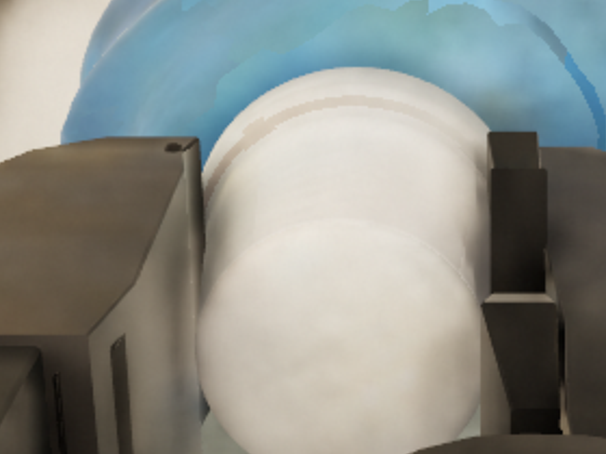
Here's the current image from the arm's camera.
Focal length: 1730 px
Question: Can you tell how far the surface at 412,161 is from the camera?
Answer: That's 117 mm.

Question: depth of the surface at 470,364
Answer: Roughly 110 mm.

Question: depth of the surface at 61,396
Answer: I'd estimate 92 mm.

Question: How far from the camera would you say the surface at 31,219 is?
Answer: 107 mm or so.

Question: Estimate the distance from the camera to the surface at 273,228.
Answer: Somewhere near 109 mm.

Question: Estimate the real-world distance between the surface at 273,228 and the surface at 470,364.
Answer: Approximately 15 mm.

